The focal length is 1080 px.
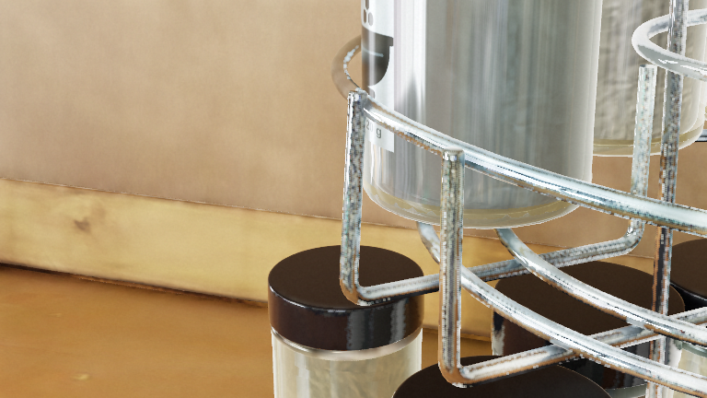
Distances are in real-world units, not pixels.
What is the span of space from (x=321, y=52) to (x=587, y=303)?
0.983ft

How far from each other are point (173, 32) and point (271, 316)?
20.8 cm

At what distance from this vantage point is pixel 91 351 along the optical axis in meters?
0.45

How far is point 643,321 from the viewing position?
0.16 meters

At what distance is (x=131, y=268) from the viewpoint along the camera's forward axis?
508mm

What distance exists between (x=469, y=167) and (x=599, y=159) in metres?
0.30

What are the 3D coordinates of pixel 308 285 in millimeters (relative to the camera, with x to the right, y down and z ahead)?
(-12, 24, 300)

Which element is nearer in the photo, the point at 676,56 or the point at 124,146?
the point at 676,56

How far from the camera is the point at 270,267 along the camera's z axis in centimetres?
48.3

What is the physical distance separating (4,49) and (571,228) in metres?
0.27

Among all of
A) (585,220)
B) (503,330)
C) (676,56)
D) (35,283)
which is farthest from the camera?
(35,283)

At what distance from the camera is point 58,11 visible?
49.1 cm

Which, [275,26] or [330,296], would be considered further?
[275,26]

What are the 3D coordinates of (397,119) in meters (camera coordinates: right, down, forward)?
(0.006, -0.011, 0.151)

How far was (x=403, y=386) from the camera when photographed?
0.22 metres

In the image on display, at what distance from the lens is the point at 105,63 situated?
0.49 m

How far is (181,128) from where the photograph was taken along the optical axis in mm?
484
